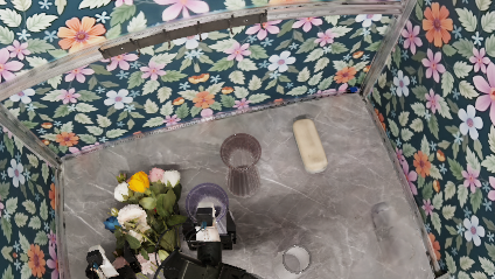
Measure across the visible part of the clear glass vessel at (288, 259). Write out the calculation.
Actual span ~ 6.4 cm
Endpoints: (282, 251), (301, 274)
Span in pixels = sqrt((301 - 282)**2 + (274 - 251)**2) = 30 px
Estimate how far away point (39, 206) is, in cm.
79.5
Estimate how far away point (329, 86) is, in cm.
102.8
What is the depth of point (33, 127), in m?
0.74
